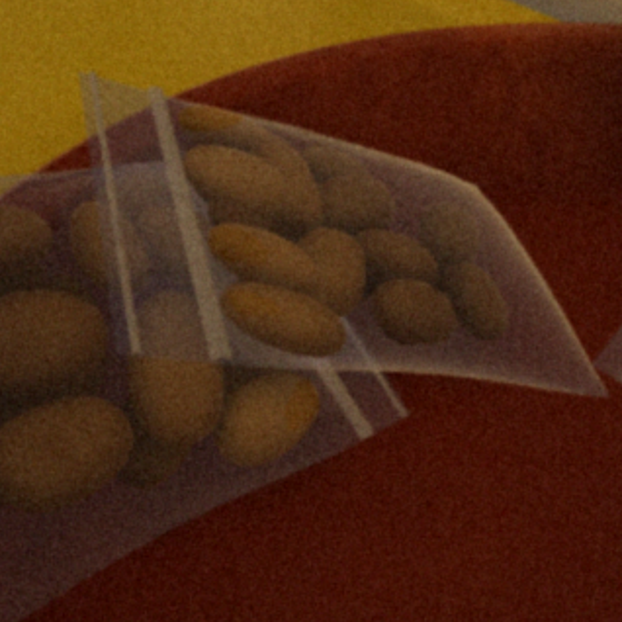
the spot at pixel (x=619, y=425) distance to camera	10.0 centimeters.
depth of the spot at pixel (x=182, y=120)	8.9 centimeters.
closer to camera (the spot at pixel (x=188, y=59) vs the filled bag at pixel (x=329, y=280))	The filled bag at pixel (x=329, y=280).
the spot at pixel (x=169, y=538) distance from viewpoint	7.5 centimeters.
the spot at pixel (x=619, y=425) ↔ the filled bag at pixel (x=329, y=280) distance	5.4 centimeters.
closest between the spot at pixel (x=259, y=621) and the spot at pixel (x=611, y=239)	The spot at pixel (x=259, y=621).
the spot at pixel (x=466, y=576) distance to camera	7.8 centimeters.
